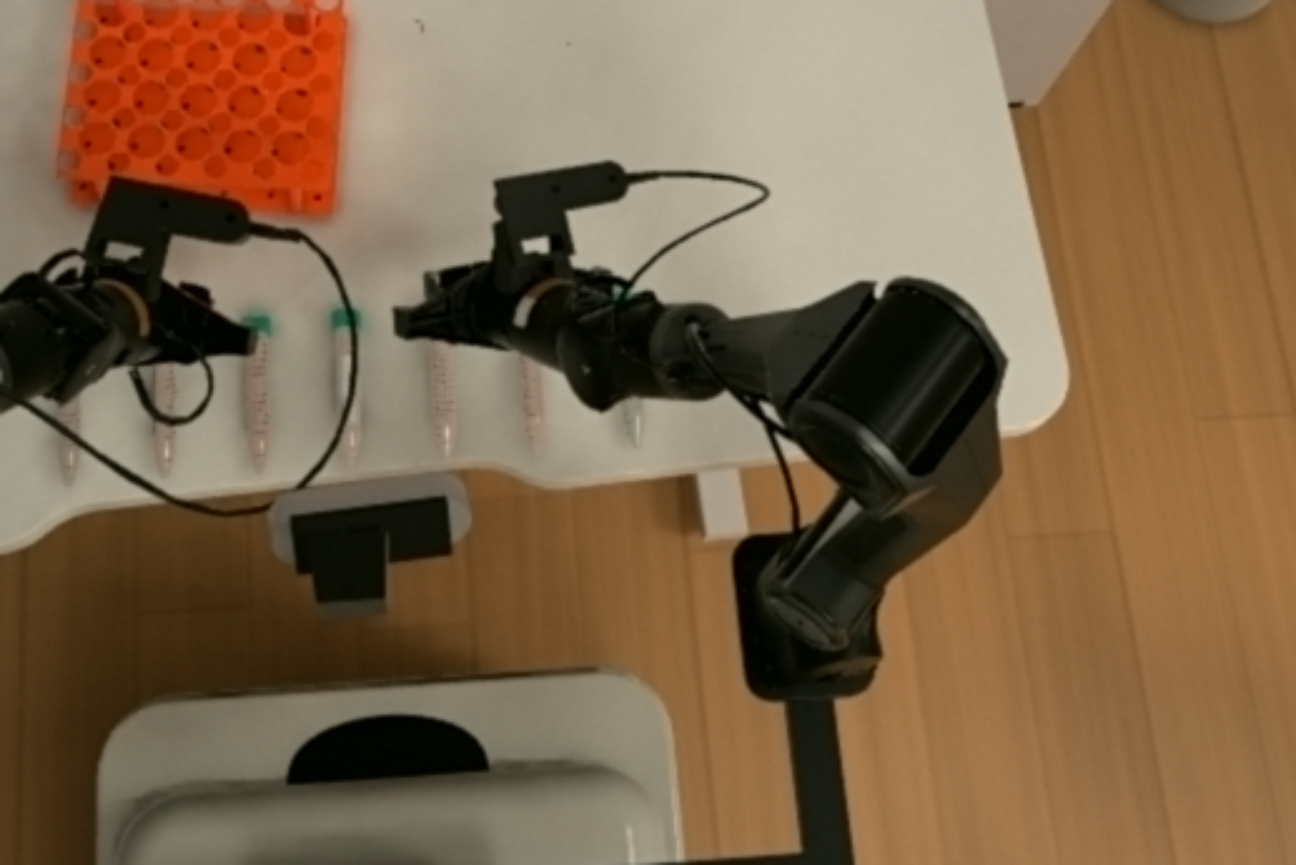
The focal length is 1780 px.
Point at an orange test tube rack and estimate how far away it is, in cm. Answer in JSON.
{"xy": [266, 33], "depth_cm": 136.9}
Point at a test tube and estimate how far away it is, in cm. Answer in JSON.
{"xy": [261, 404], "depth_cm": 131.1}
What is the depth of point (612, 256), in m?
1.380
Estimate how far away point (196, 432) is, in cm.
132.0
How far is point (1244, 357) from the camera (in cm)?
216.7
